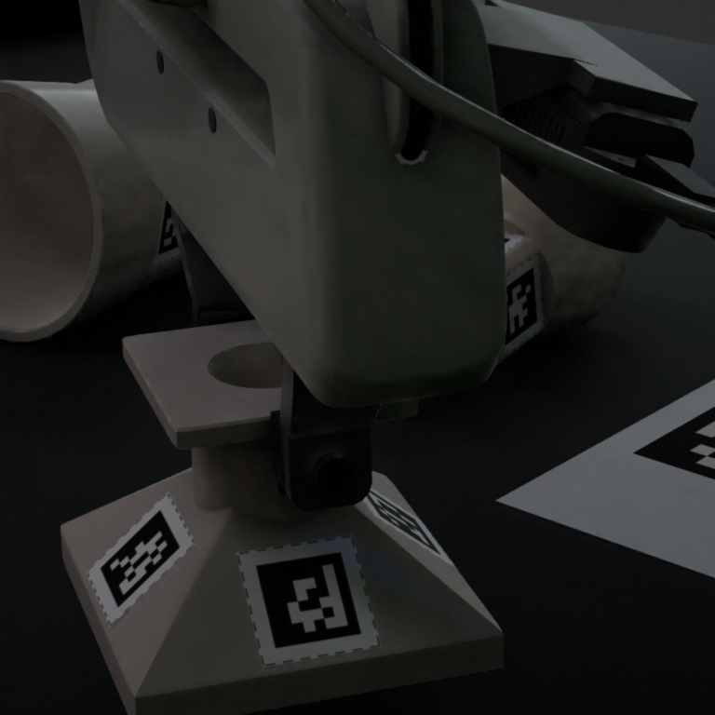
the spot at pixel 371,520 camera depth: 20.8 in
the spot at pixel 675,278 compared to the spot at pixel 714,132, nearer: The spot at pixel 675,278
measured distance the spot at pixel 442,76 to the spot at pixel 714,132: 23.8 in
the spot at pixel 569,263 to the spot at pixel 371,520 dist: 9.3 in
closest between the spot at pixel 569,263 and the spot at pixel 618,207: The spot at pixel 618,207
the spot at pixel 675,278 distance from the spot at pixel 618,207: 15.0 in
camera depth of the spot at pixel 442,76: 15.7 in
